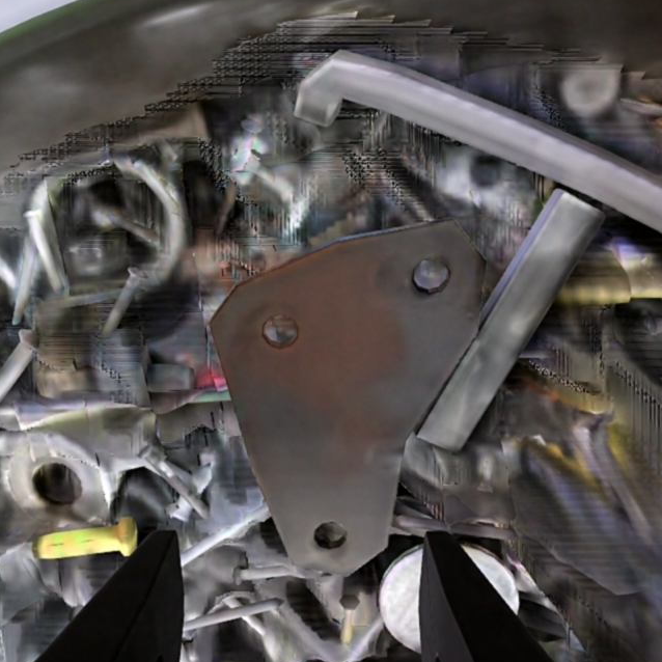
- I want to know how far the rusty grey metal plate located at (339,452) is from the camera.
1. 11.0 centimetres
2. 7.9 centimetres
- 1
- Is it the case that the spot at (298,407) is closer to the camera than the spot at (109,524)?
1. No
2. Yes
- 2
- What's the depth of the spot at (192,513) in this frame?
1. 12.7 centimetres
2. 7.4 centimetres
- 1
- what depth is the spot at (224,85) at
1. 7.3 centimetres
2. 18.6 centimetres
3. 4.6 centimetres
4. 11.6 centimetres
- 4
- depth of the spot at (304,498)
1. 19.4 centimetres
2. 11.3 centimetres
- 2
